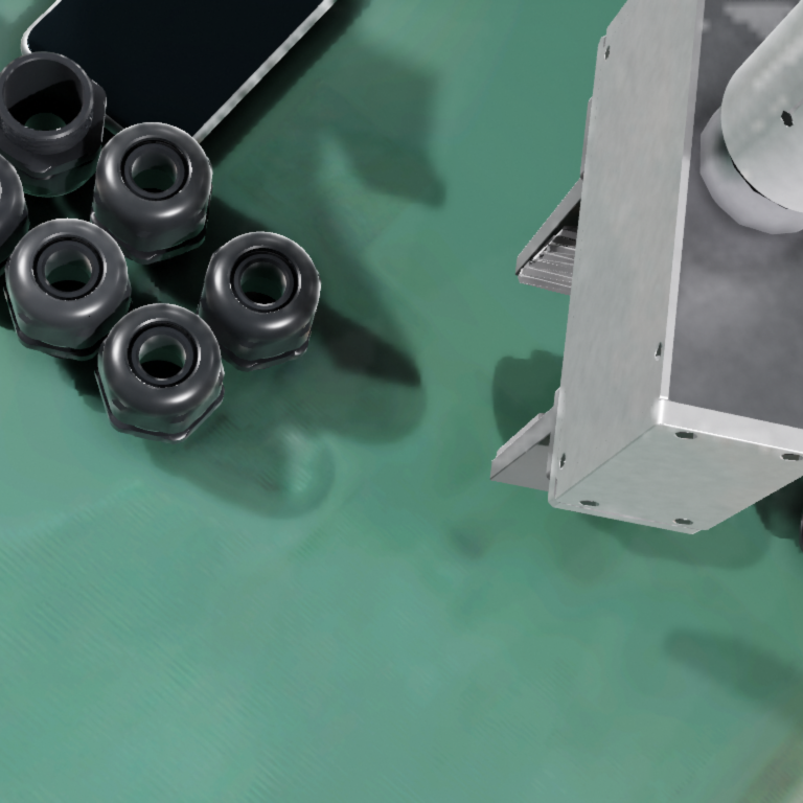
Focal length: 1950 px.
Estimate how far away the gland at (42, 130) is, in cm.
66.5
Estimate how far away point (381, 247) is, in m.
0.715
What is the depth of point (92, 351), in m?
0.662
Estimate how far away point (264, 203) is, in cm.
71.2
